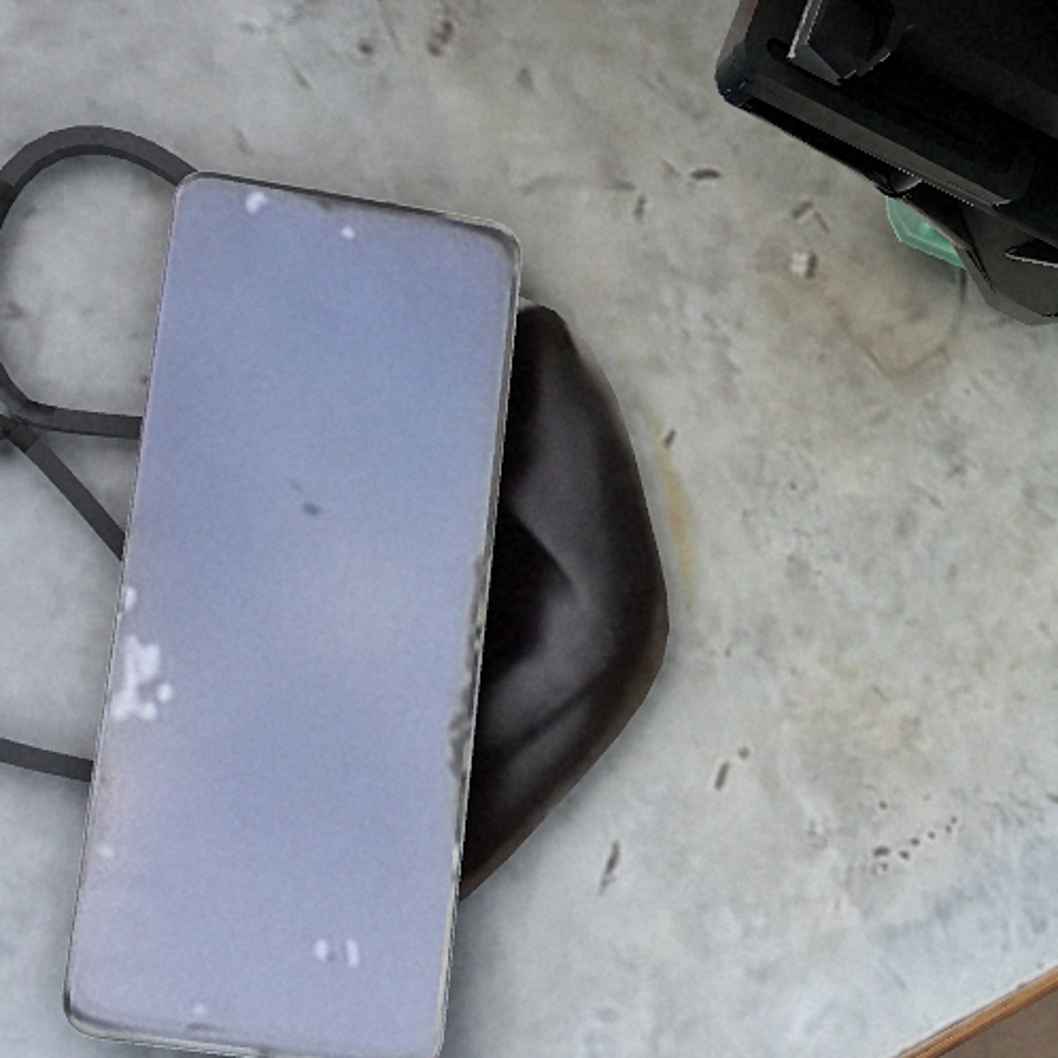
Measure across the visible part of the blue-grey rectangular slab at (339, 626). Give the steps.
Actual span: about 7.1 cm
Edges: (117, 600), (482, 644)
Span in pixels = sqrt((482 - 117)^2 + (644 - 600)^2) = 368 px
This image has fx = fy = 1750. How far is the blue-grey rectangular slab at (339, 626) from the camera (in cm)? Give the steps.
Depth = focal length * actual span / span in pixels = 1750 * 7.1 / 368 = 33.8 cm
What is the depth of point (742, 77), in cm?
26.4
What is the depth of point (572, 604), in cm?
36.3
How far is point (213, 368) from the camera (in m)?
0.35
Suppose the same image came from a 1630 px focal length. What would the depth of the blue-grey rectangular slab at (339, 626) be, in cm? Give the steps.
Depth = focal length * actual span / span in pixels = 1630 * 7.1 / 368 = 31.4 cm
